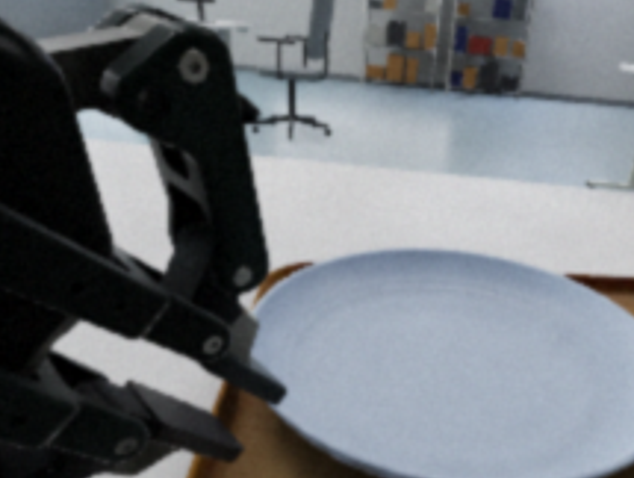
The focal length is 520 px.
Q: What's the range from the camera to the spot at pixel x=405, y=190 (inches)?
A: 22.4
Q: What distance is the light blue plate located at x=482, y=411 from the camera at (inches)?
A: 8.4
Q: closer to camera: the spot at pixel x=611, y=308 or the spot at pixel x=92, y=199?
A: spot at pixel x=92, y=199
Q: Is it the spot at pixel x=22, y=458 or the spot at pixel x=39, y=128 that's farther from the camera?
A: spot at pixel x=22, y=458
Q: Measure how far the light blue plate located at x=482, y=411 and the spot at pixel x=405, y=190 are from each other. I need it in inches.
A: 14.9
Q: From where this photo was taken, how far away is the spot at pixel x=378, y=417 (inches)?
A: 8.3
